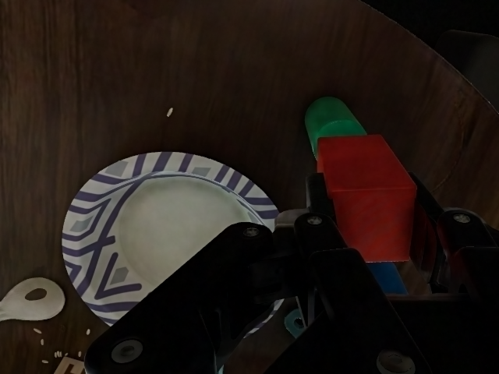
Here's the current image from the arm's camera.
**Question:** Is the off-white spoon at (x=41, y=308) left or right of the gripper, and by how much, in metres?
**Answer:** left: 0.217 meters

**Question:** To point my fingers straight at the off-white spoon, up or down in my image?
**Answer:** down

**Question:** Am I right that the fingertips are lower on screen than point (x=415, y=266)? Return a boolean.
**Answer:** false

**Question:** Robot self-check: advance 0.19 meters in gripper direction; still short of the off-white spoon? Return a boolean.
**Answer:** false

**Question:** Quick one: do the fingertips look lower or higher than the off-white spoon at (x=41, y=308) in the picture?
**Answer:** higher

